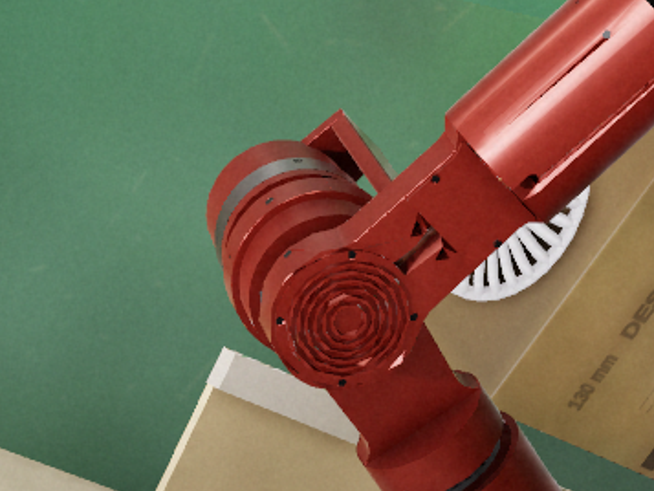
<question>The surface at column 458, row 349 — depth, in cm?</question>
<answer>209 cm</answer>
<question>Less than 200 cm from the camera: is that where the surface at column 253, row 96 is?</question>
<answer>no</answer>
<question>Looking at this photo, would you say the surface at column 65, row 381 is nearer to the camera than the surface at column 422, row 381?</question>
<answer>no</answer>
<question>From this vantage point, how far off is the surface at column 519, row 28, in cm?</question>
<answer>242 cm</answer>
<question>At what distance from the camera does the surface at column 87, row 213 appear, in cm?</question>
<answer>264 cm</answer>
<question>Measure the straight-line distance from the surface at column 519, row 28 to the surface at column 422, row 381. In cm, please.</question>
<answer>83 cm</answer>
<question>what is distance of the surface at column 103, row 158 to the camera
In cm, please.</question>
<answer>265 cm</answer>
